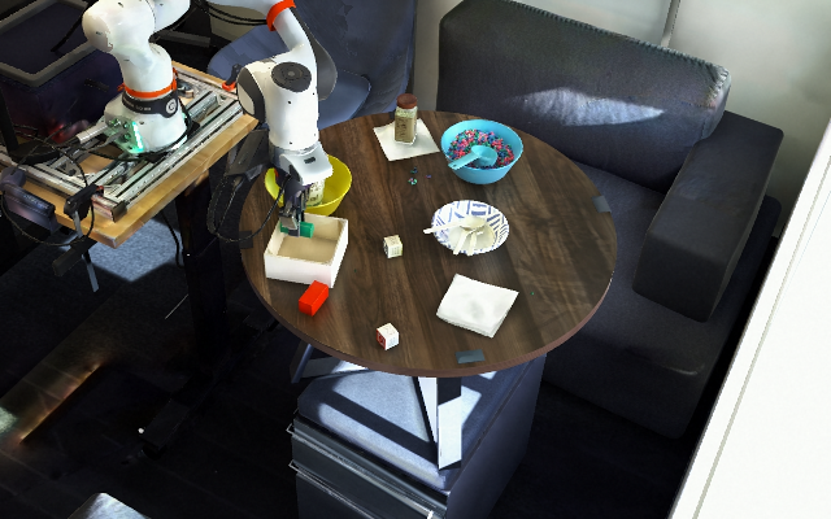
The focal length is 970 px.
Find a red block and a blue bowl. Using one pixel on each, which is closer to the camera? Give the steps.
Red block: at (310, 295), depth ≈ 180.4 cm
Blue bowl: at (468, 174), depth ≈ 205.6 cm
Depths: 180.4 < 205.6
Closer: red block
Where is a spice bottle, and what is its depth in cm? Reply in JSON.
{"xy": [409, 120], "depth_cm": 212.8}
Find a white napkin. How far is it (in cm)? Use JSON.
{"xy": [395, 148], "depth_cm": 216.5}
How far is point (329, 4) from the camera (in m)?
3.606
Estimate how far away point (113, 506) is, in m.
2.276
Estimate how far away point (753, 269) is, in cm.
296.4
